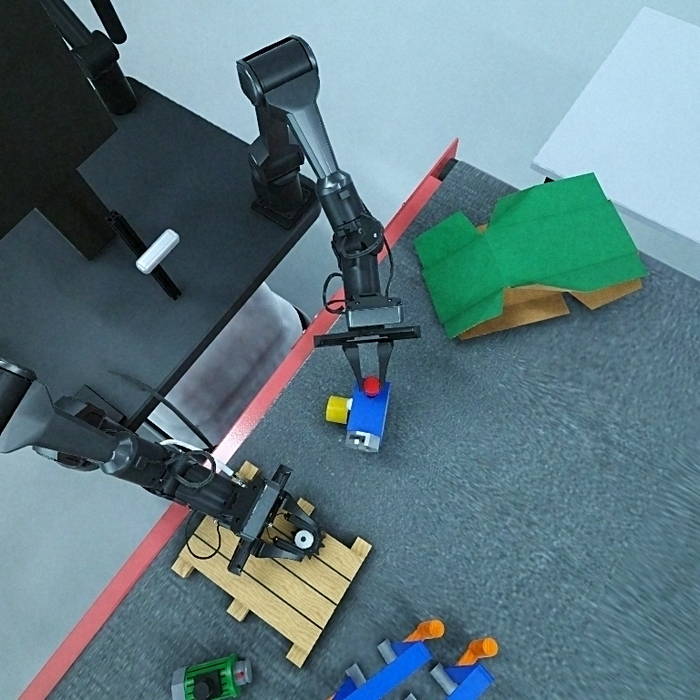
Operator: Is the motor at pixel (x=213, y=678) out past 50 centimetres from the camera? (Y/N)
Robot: Y
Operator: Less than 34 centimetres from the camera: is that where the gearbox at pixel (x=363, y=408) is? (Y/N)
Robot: N
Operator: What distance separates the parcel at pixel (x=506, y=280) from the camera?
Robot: Depth: 89.5 centimetres.
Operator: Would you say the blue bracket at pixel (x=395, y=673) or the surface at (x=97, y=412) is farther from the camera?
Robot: The surface at (x=97, y=412) is more distant.
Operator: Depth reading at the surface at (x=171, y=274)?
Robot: I'd estimate 106.7 centimetres.
